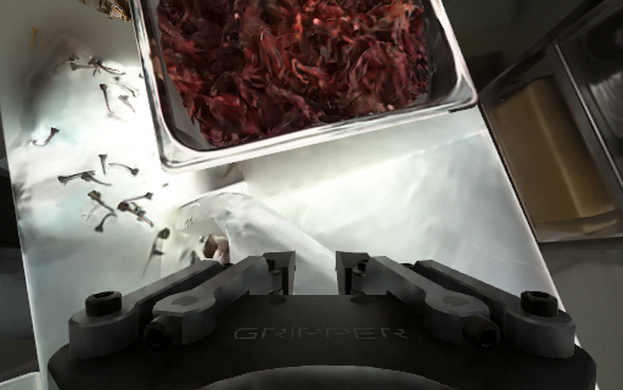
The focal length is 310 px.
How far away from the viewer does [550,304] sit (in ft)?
0.169

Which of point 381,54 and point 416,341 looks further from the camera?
point 381,54

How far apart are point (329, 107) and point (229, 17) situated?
0.451 ft

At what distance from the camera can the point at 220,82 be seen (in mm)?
321

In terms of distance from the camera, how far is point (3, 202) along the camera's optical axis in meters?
0.631

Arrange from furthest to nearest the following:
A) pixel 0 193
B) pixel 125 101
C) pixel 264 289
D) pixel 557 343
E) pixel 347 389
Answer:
pixel 0 193
pixel 125 101
pixel 264 289
pixel 557 343
pixel 347 389

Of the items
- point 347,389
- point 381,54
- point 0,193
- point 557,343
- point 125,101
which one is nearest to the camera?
point 347,389

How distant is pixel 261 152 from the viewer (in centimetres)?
29.5

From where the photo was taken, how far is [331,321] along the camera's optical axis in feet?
0.211

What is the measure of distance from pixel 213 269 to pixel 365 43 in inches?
11.77

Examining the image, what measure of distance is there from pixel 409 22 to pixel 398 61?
0.066 metres

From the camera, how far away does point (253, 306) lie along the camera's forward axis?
72 millimetres

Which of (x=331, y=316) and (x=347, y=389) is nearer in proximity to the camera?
(x=347, y=389)

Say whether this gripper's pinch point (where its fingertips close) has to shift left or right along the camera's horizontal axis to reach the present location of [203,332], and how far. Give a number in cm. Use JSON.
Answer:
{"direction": "left", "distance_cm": 2.1}

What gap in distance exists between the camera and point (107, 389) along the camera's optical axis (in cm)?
4.4

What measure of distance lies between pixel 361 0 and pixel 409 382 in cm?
39.1

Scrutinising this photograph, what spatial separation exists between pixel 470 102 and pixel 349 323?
334 mm

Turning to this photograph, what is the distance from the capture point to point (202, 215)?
31.6 centimetres

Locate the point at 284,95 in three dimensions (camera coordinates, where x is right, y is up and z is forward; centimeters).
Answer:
(-2.8, 10.2, 31.5)

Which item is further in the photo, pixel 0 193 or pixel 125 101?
pixel 0 193

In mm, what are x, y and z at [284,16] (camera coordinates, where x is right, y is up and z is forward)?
(-28, 180, 309)

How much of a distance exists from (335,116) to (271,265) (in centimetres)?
25.2

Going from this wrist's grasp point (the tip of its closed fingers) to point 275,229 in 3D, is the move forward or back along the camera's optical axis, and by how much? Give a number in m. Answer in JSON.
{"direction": "forward", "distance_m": 0.105}

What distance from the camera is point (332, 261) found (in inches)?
11.57

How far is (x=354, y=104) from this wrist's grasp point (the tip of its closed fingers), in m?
0.210

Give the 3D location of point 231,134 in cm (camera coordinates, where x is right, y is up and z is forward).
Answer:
(-8.9, 6.7, 34.2)

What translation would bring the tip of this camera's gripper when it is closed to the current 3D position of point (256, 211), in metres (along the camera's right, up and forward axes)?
(-0.053, 0.018, 0.116)
